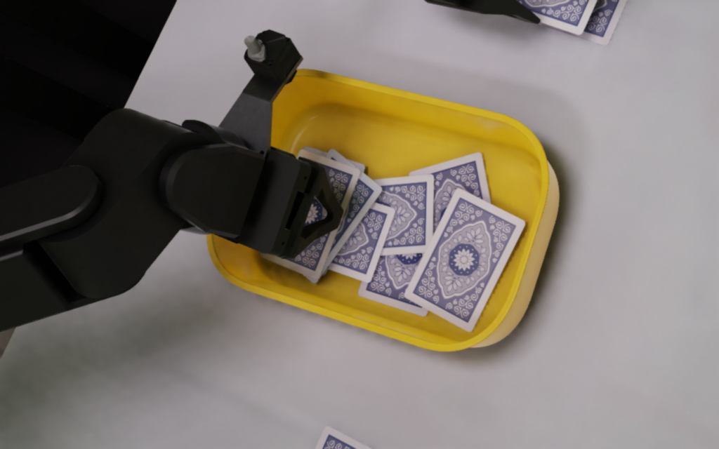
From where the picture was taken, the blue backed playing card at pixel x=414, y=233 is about 40.8 inches away.
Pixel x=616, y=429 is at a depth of 37.7 inches.
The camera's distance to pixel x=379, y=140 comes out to 42.1 inches.
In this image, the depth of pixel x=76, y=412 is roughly 44.8 inches.
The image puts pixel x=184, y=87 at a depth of 45.5 inches.
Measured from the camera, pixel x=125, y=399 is 44.2 inches away.
